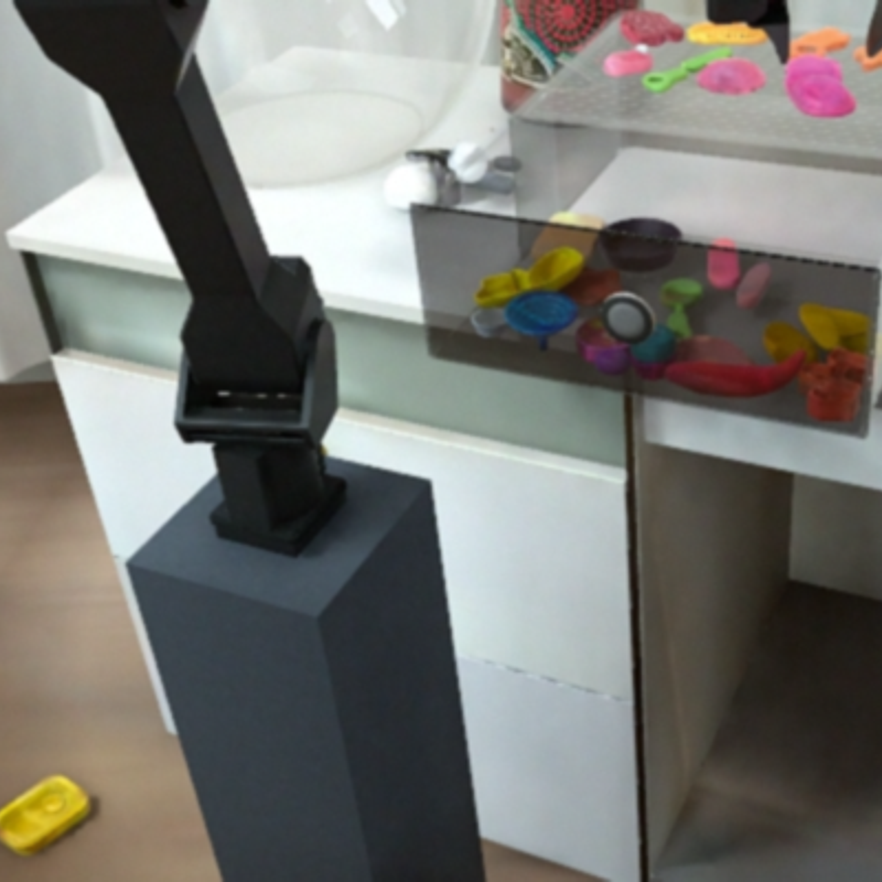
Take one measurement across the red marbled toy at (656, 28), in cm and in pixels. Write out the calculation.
Physical size: about 5.1 cm
Opposite edges: (619, 28), (680, 28)
Size in the image = 680 - 619 = 61 px
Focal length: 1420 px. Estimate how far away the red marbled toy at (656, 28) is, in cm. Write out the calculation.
Distance from the camera = focal length * physical size / size in the image = 1420 * 5.1 / 61 = 118.7 cm
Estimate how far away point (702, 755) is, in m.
1.496
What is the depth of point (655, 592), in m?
1.220
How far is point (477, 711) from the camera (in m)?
1.367
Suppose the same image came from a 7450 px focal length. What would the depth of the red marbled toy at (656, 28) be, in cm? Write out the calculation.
Distance from the camera = focal length * physical size / size in the image = 7450 * 5.1 / 61 = 622.9 cm
